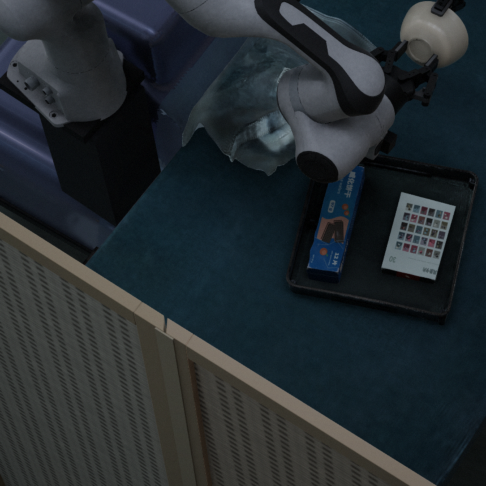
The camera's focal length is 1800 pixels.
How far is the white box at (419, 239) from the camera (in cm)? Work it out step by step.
True size ≈ 9.5 cm
Edges: (390, 232), (444, 246)
Size in pixels = √((444 - 390)² + (246 - 232)²) = 56 px
Distance = focal length · true size / size in pixels = 1800 · 9.5 / 56 = 305.4 cm
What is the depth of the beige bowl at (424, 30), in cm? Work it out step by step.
True size ≈ 11.6 cm
Edges: (402, 20), (465, 52)
Size in pixels = √((465 - 402)² + (52 - 20)²) = 71 px
Distance = focal length · true size / size in pixels = 1800 · 11.6 / 71 = 294.1 cm
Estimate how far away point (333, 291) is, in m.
3.040
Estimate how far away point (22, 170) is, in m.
3.607
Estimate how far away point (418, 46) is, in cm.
296.4
